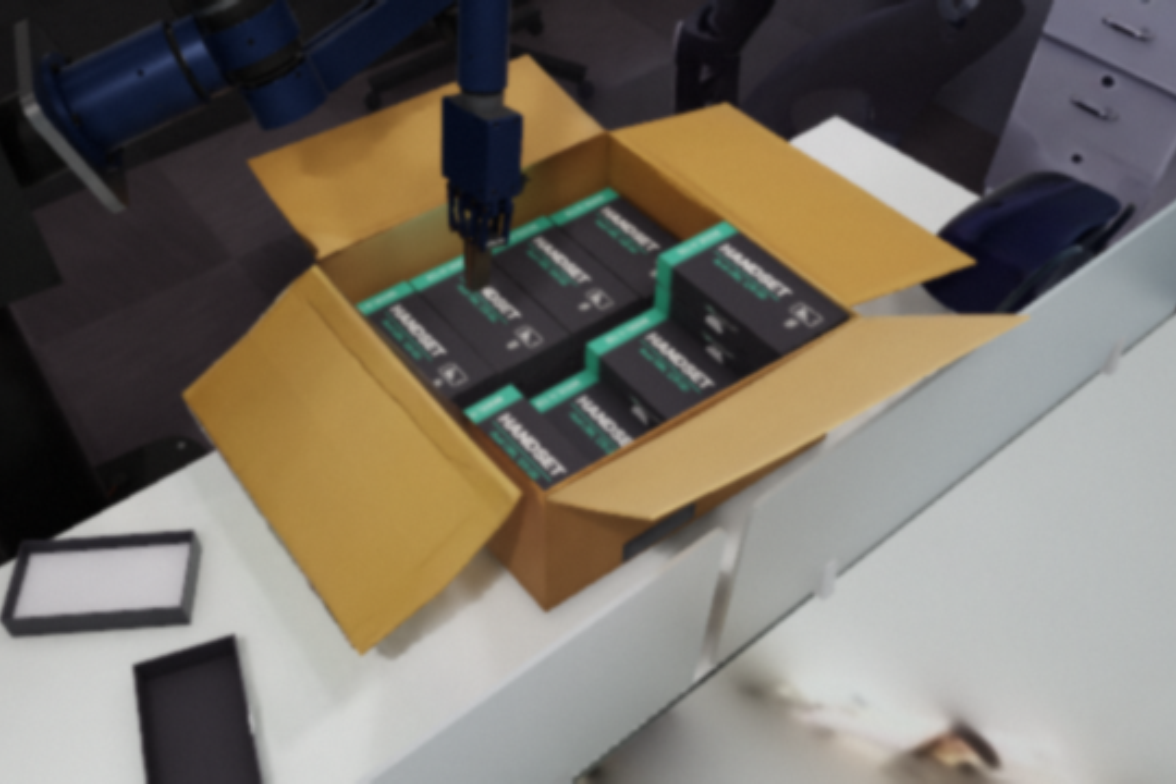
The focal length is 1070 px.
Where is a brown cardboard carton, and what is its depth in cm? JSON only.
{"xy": [395, 519], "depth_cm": 105.8}
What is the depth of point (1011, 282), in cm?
127.4
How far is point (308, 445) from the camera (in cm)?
114.3
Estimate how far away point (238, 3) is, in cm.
105.7
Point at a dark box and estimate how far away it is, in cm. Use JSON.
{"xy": [201, 721], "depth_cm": 109.2}
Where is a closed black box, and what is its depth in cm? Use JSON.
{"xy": [700, 327], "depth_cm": 122.8}
